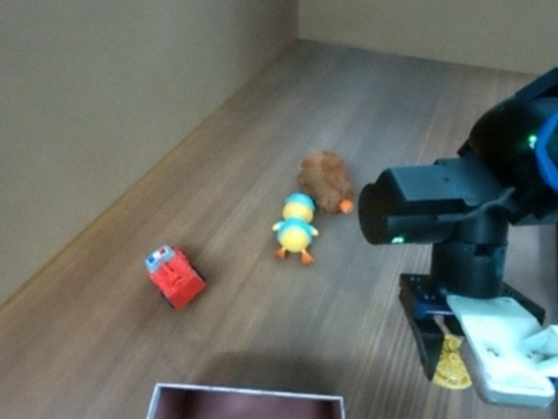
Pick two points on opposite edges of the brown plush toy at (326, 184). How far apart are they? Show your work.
Real size ≈ 11.9 cm
Edges: (313, 152), (338, 214)
Apparent size = √((338 - 313)² + (214 - 152)²) = 67 px
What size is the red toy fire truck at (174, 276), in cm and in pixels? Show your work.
Real size ≈ 8.8 cm
Edges: (154, 252), (192, 298)
Apparent size = √((192 - 154)² + (298 - 252)²) = 60 px
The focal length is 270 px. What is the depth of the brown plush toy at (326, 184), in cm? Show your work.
Depth = focal length · real size / apparent size = 270 · 11.9 / 67 = 48.0 cm
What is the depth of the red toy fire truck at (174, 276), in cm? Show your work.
Depth = focal length · real size / apparent size = 270 · 8.8 / 60 = 39.6 cm
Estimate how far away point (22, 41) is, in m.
0.349
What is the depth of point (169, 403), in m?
0.300
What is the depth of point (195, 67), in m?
0.609
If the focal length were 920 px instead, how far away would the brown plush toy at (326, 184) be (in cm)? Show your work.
Depth = focal length · real size / apparent size = 920 · 11.9 / 67 = 163.4 cm
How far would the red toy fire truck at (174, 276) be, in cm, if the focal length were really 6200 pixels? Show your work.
Depth = focal length · real size / apparent size = 6200 · 8.8 / 60 = 909.3 cm
